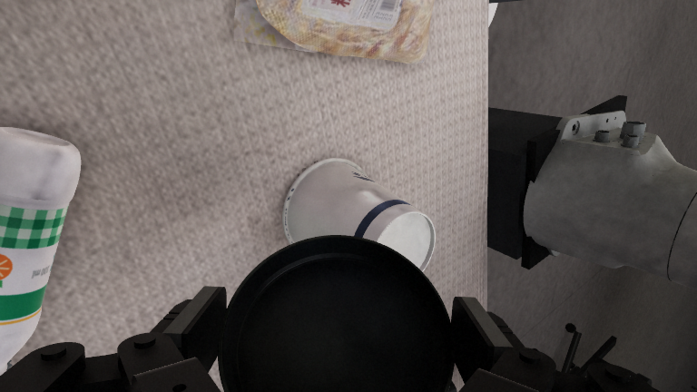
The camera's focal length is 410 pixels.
Compare the depth of pixel (x=585, y=389) and pixel (x=623, y=235). Which is farther?
Answer: pixel (x=623, y=235)
Camera-to-pixel (x=672, y=236) range? (in mm)
Answer: 375 mm
Which is closer to the camera if you compare pixel (x=7, y=372) and pixel (x=286, y=118)?
Answer: pixel (x=7, y=372)
closer one? pixel (x=298, y=147) / pixel (x=538, y=357)
Answer: pixel (x=538, y=357)
